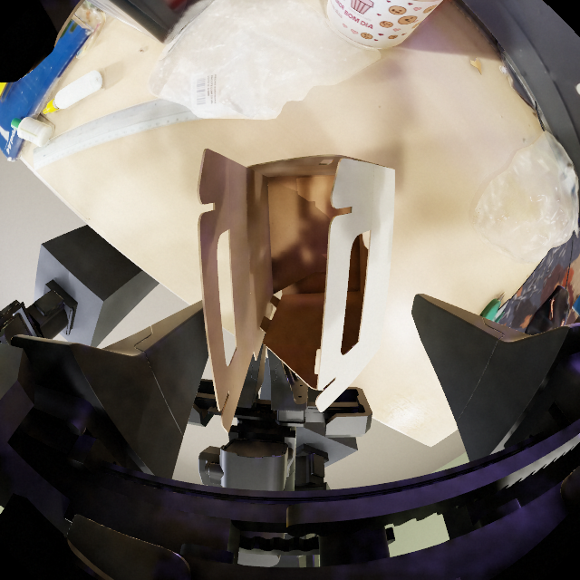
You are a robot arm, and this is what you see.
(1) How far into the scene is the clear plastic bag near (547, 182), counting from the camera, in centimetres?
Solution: 16.3cm.
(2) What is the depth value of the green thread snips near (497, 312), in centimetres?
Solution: 27.1cm.
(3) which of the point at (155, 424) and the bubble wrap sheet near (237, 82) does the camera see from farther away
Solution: The bubble wrap sheet near (237, 82).
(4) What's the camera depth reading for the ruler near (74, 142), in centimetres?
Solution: 19.9cm.
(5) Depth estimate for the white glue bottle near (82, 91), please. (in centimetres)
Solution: 15.9cm.
